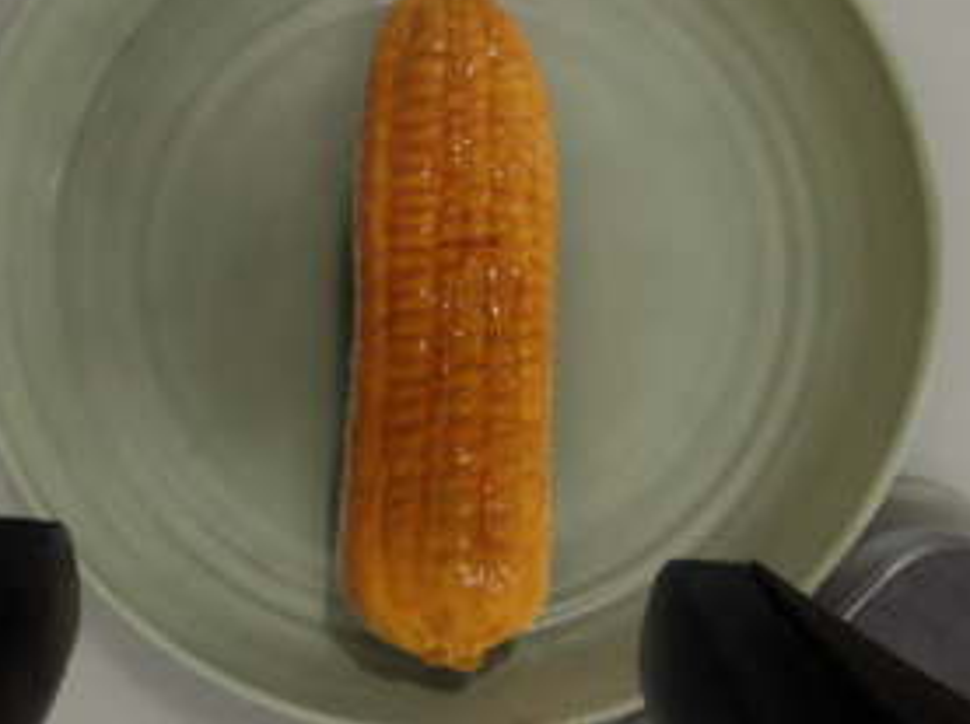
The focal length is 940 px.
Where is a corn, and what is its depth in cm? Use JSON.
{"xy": [446, 592], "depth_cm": 16.2}
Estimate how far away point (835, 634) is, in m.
0.097
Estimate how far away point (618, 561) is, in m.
0.202
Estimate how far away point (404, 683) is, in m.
0.188
